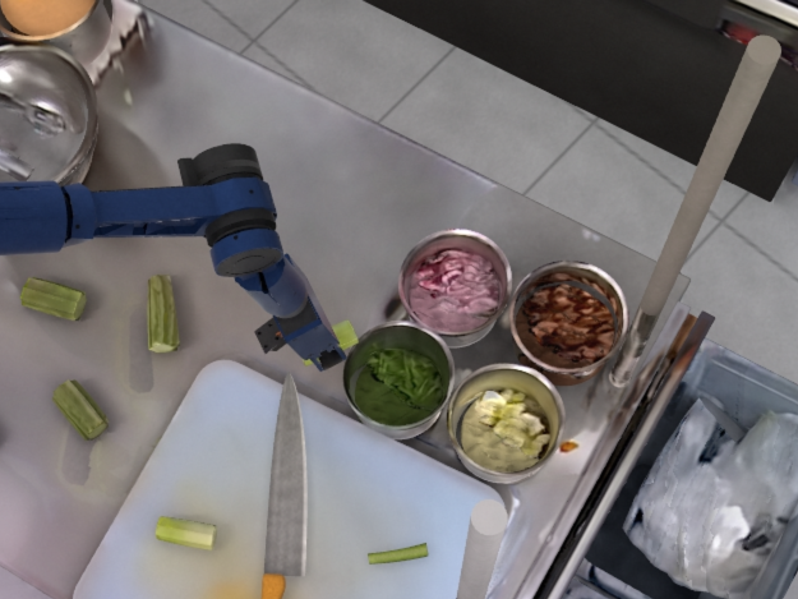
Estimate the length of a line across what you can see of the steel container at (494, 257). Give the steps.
Real size: about 12.8 cm
Edge pixels: (409, 251), (500, 314)
Size in pixels = sqrt((500 - 409)^2 + (314 - 251)^2) = 111 px
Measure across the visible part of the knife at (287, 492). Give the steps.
Real size: about 4.3 cm
Edge pixels: (269, 491), (307, 494)
Size in pixels = sqrt((307 - 269)^2 + (494 - 491)^2) = 38 px
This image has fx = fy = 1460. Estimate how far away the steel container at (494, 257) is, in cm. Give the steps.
Distance from the camera = focal length * real size / size in pixels = 1460 * 12.8 / 111 = 168.4 cm
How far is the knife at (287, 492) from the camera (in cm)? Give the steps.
Distance from the camera = focal length * real size / size in pixels = 1460 * 4.3 / 38 = 165.2 cm
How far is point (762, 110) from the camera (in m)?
2.43
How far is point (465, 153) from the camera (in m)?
2.75
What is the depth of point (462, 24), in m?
2.74
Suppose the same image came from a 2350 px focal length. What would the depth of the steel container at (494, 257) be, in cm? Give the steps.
Distance from the camera = focal length * real size / size in pixels = 2350 * 12.8 / 111 = 271.0 cm
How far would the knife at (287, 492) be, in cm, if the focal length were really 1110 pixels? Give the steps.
Distance from the camera = focal length * real size / size in pixels = 1110 * 4.3 / 38 = 125.6 cm
